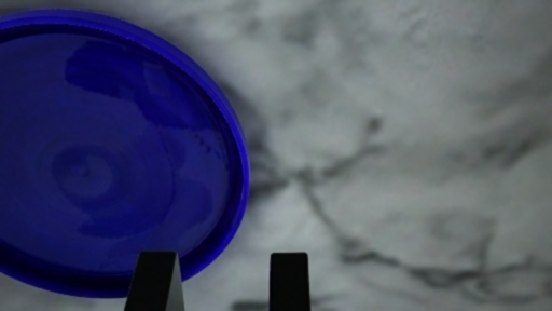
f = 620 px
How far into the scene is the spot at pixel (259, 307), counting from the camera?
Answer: around 19.8 centimeters
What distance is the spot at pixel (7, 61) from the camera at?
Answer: around 14.6 centimeters
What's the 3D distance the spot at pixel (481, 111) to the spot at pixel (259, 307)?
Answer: around 9.2 centimeters
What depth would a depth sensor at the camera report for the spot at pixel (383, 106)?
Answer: around 15.8 centimeters
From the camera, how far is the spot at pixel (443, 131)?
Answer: around 16.2 centimeters
